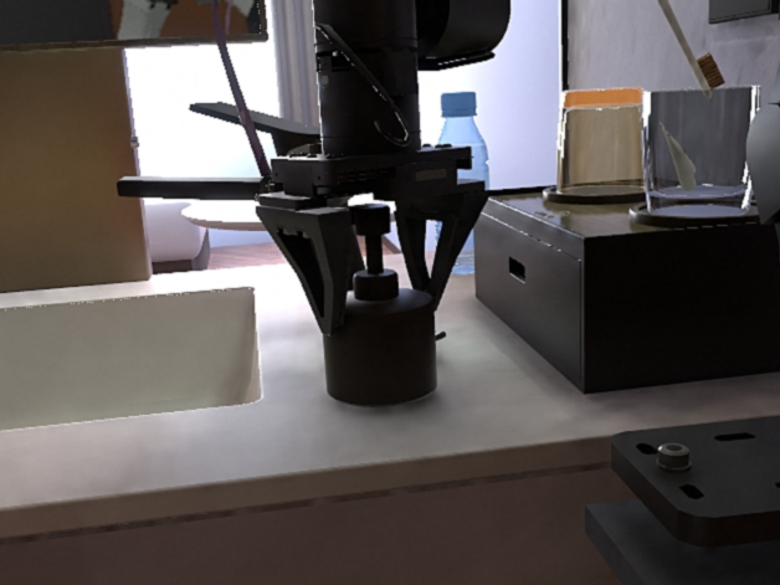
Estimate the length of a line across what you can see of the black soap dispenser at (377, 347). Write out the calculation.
Actual span ≈ 6.6 cm
Opposite edges: (324, 350), (435, 345)
Apparent span = √((435 − 324)² + (350 − 345)²) = 111 px
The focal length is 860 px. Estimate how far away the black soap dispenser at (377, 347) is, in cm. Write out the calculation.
Depth = focal length × actual span ÷ apparent span = 860 × 6.6 ÷ 111 = 51.1 cm
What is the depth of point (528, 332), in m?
0.610
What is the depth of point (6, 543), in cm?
40.9
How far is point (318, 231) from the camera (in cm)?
44.6
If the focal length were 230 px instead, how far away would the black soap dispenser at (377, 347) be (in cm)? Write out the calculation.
Depth = focal length × actual span ÷ apparent span = 230 × 6.6 ÷ 111 = 13.7 cm
